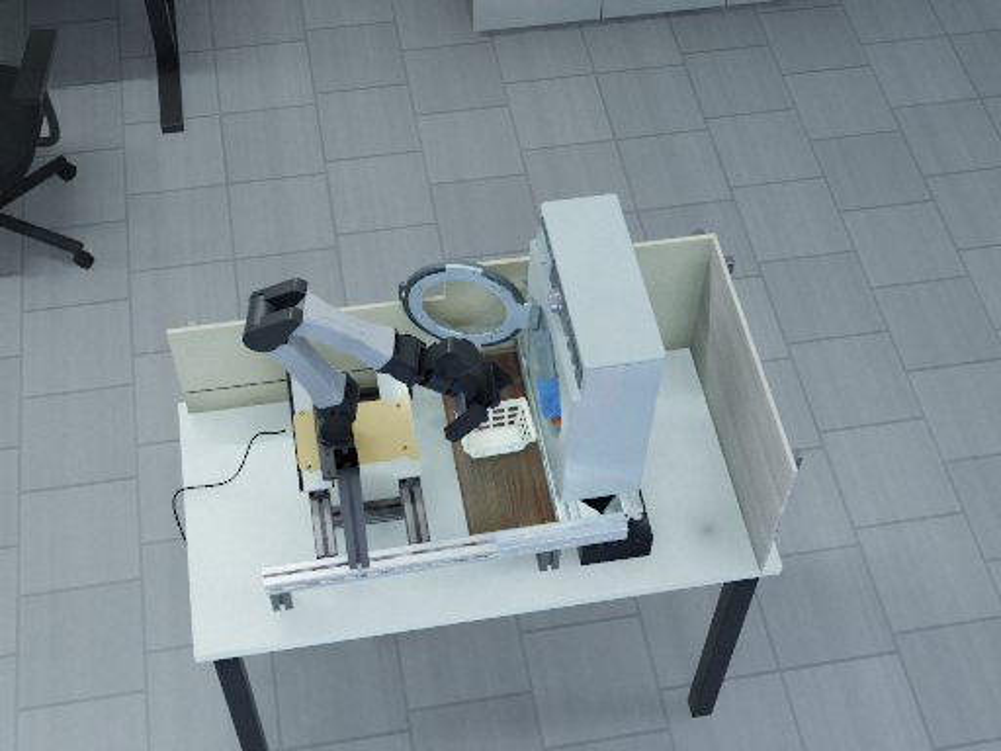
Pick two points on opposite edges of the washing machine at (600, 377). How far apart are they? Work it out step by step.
True size ≈ 57.4 cm
Opposite edges: (559, 199), (627, 492)
Apparent size = √((627 − 559)² + (492 − 199)²) = 301 px
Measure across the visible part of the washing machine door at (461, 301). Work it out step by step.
True size ≈ 25.8 cm
Opposite edges: (398, 289), (529, 315)
Apparent size = √((529 − 398)² + (315 − 289)²) = 134 px
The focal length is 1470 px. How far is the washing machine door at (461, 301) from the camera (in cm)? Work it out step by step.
Distance = focal length × true size / apparent size = 1470 × 25.8 / 134 = 283.0 cm
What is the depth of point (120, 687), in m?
3.529
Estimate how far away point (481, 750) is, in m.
3.458
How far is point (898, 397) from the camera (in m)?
4.077
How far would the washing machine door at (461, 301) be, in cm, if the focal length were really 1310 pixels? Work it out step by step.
Distance = focal length × true size / apparent size = 1310 × 25.8 / 134 = 252.2 cm
